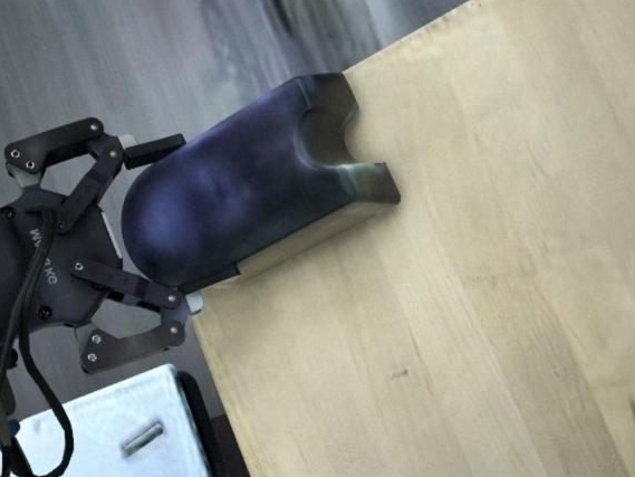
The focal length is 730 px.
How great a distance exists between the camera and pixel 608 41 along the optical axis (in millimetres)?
419

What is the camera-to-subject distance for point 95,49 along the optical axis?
159.8 centimetres

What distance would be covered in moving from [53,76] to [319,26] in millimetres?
657

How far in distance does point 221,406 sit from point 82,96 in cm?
74.8

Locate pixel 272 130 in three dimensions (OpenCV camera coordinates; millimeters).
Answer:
(-26, -64, 431)

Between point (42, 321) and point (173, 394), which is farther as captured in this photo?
point (173, 394)

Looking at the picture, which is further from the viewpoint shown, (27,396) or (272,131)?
(27,396)

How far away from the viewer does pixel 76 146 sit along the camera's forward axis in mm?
437

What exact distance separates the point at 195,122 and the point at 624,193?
46.76 inches

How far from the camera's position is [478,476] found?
1.492ft

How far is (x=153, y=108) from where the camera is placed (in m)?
1.545

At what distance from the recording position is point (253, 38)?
1.450m

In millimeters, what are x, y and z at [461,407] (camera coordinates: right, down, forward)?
(89, 104, 457)

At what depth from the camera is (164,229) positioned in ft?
1.517

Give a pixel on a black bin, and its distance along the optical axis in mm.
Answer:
(250,193), 438 mm

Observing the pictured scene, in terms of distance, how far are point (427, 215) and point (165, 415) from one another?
1.187 ft

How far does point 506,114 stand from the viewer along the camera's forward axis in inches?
17.38

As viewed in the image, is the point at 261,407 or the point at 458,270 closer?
the point at 458,270
